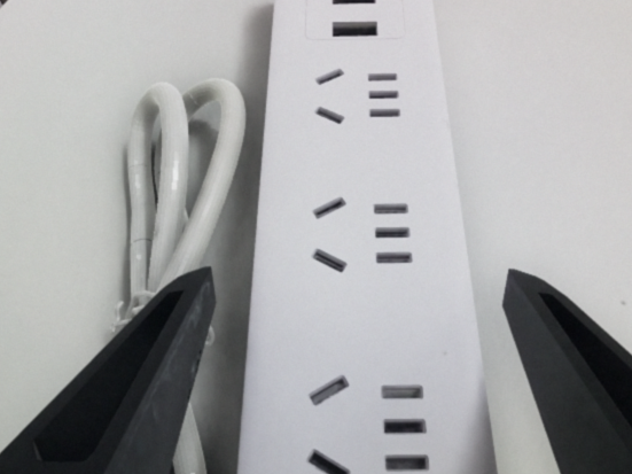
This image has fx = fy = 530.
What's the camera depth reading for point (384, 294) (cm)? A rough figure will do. approximately 11 centimeters
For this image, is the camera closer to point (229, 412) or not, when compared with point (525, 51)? yes
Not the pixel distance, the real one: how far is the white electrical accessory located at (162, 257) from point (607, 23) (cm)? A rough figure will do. approximately 18 centimeters
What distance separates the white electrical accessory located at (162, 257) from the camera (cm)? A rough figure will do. approximately 13 centimeters
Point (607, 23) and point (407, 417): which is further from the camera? point (607, 23)
